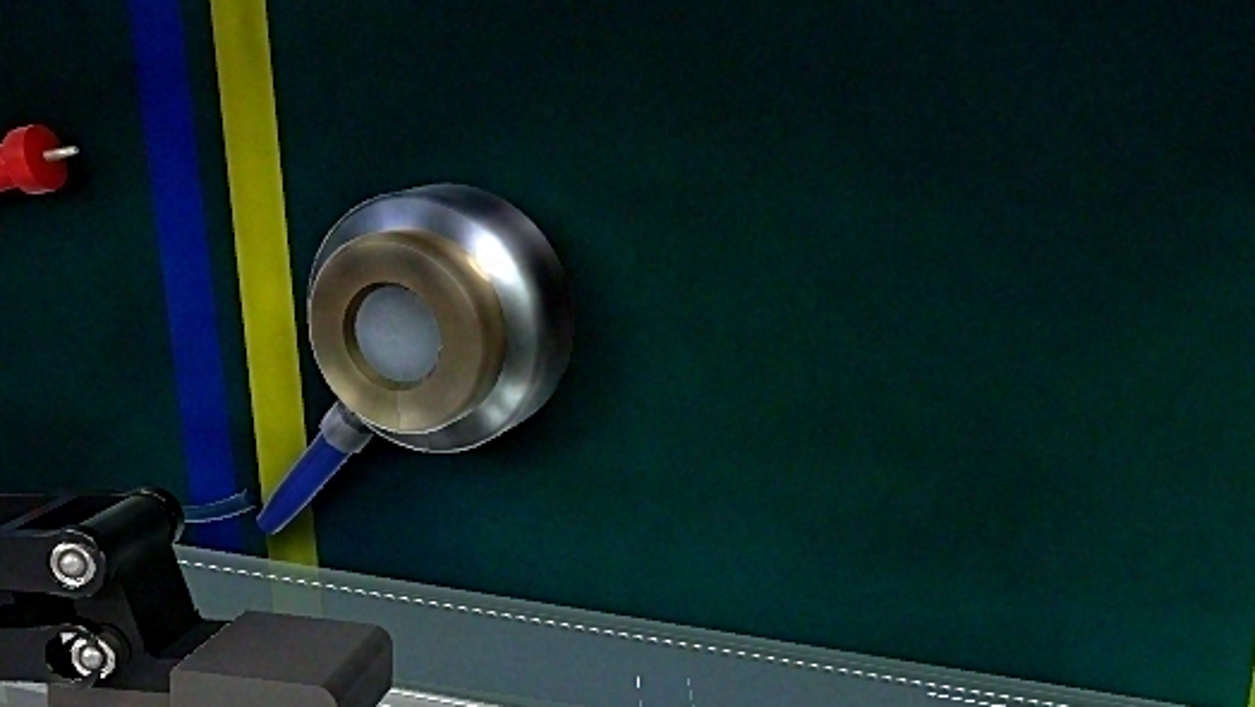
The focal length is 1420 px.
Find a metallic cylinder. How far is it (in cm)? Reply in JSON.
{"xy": [449, 317], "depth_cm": 29.8}
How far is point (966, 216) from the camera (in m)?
0.288
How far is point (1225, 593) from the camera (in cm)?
29.3
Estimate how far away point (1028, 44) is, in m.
0.275
